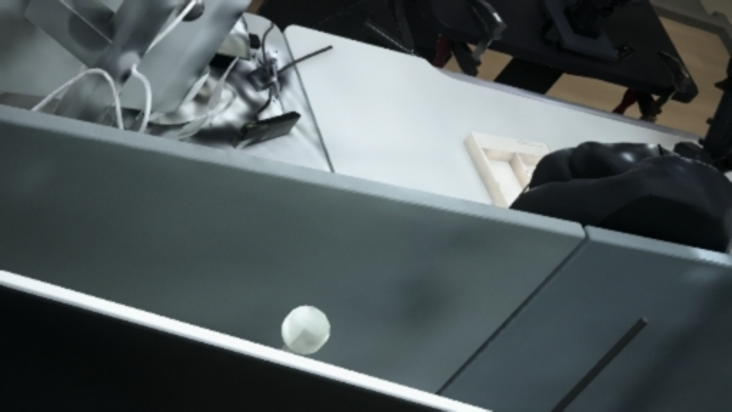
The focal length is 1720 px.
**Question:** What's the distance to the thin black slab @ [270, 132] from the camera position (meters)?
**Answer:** 2.60 m

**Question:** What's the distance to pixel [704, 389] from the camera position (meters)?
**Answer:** 2.56 m

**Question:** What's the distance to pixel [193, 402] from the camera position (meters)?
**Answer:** 1.42 m

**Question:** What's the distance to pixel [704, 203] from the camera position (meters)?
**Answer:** 2.25 m

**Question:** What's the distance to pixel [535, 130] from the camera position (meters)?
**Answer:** 3.09 m

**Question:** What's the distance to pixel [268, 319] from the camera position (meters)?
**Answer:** 2.10 m

